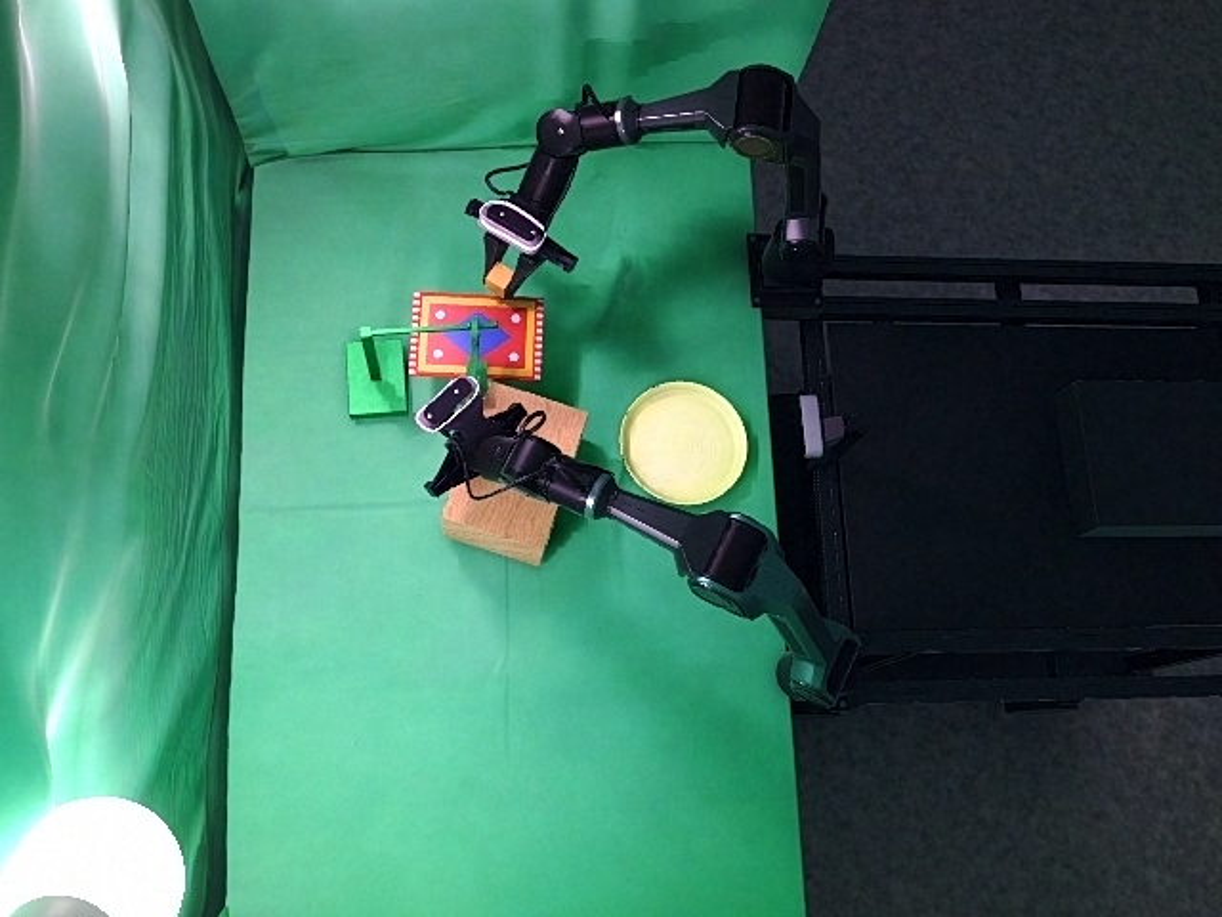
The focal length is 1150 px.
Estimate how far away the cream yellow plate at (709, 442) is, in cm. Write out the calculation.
Physical span ≈ 18.3 cm
Opposite edges: (621, 443), (746, 443)
Span in the image = 746 - 621 = 125 px
Distance from the camera = focal length × physical span / span in the image = 1150 × 18.3 / 125 = 168.4 cm
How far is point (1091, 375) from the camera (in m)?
1.848
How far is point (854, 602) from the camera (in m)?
1.694
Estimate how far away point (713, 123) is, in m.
1.359
